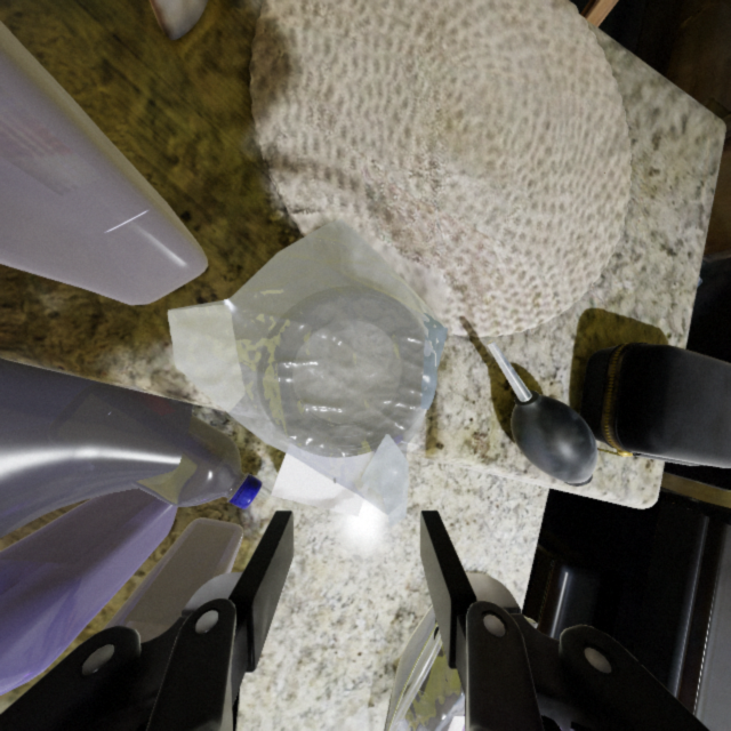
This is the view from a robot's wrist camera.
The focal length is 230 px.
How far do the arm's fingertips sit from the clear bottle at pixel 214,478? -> About 0.189 m from the clear bottle at pixel 214,478.
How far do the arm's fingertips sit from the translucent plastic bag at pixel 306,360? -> About 0.097 m from the translucent plastic bag at pixel 306,360.
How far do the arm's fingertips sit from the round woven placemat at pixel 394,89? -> About 0.319 m from the round woven placemat at pixel 394,89.
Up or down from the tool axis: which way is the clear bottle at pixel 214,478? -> In gripper coordinates, pointing straight at the clear bottle at pixel 214,478 requires the gripper to move down.
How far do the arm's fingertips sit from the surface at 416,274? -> About 0.182 m from the surface at 416,274.
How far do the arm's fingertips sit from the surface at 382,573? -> About 0.297 m from the surface at 382,573.
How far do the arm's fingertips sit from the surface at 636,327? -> About 0.355 m from the surface at 636,327.
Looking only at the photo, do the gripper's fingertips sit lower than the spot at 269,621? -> No.
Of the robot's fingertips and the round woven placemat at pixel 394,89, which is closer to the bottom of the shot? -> The robot's fingertips are nearer the bottom of the shot than the round woven placemat at pixel 394,89.
